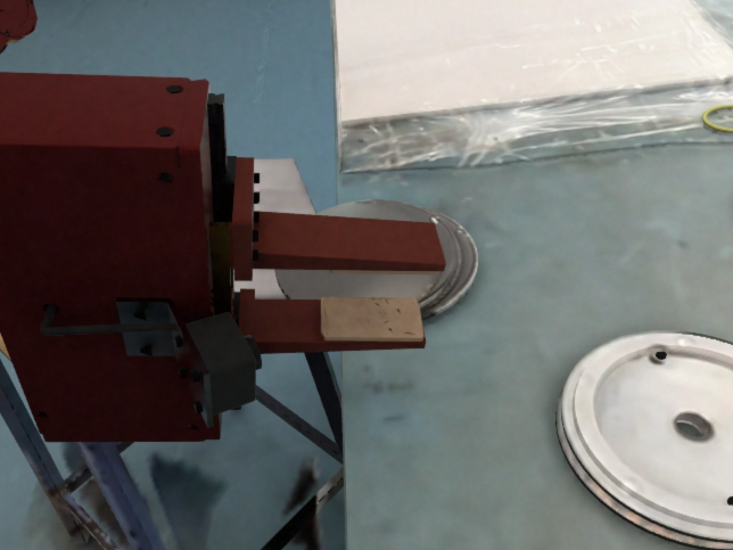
Q: Depth reading at the flat white rectangular sheet seen at (644, 38)?
A: 50.1 centimeters.
Q: Depth reading at point (305, 246)?
A: 23.0 centimeters.
Q: Depth reading at point (620, 377)?
A: 28.0 centimeters.
Q: Depth reading at point (189, 167)?
A: 18.7 centimeters.
Q: Depth reading at point (439, 313)?
A: 32.6 centimeters.
